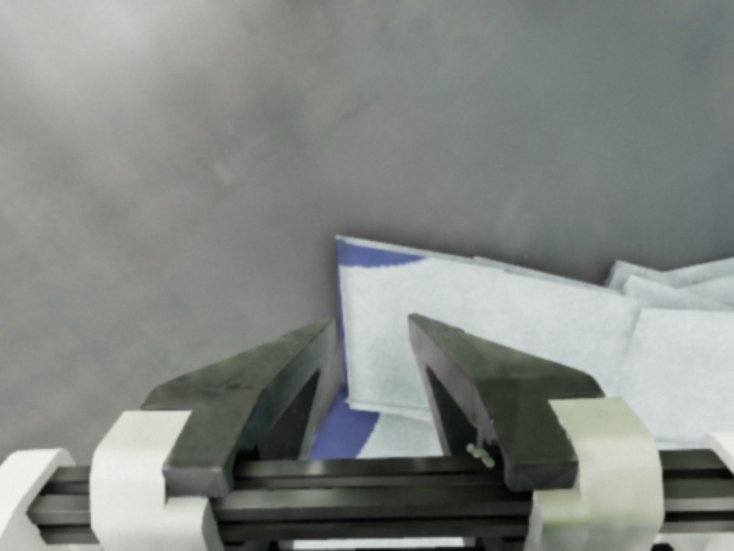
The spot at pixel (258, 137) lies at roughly 17.7 centimeters from the camera.
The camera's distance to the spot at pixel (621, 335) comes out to 20.6 centimeters.
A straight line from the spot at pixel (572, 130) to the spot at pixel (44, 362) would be 26.3 centimeters long.
